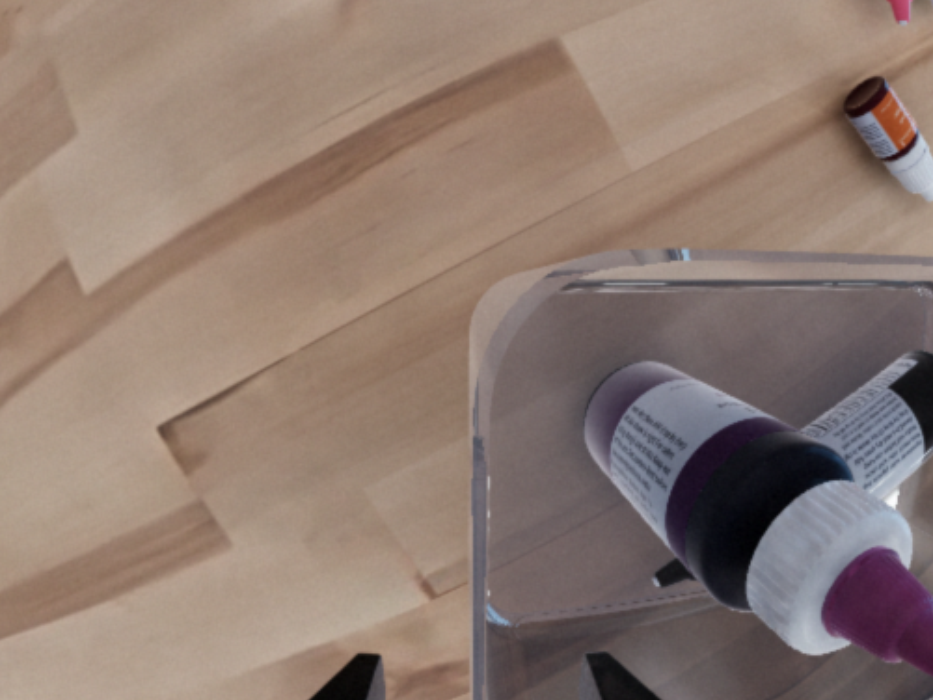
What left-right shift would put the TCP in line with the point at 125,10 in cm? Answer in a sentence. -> The lateral move that lines the hand up with the point at 125,10 is 10.6 cm left.
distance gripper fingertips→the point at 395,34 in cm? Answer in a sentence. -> The separation between the fingertips and the point at 395,34 measures 15.1 cm.
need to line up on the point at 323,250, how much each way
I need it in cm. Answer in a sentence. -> To face the point at 323,250 head-on, the hand should translate 4.2 cm left and 6.5 cm up.
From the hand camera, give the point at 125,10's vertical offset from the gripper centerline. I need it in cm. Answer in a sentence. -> The end-effector-frame vertical offset from the gripper line to the point at 125,10 comes out to 13.9 cm up.
